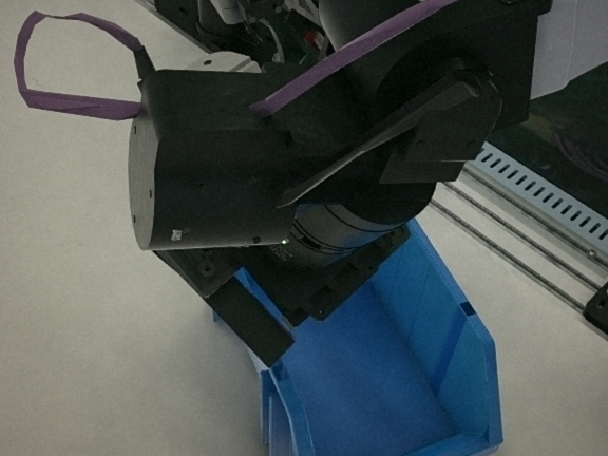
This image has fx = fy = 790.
> How much farther from the camera is pixel column 3, row 169 than pixel column 464, row 114 in centimeters? Leave out the unit.
49.9
> Find the distance between pixel column 3, row 169 and pixel column 265, row 129. Give it in centimeters. Leave out the unit.
55.4
> Camera distance of pixel column 383, row 65 in centimeters? Leave out the unit.
27.6
> What's the camera's distance to pixel column 156, row 261 in centimeters? Leave out the unit.
71.2
> How far is pixel column 341, row 14 from where the picture was taken in centimeters? Leave out the unit.
30.4
> closer one? pixel column 265, row 129 / pixel column 308, row 375
pixel column 265, row 129
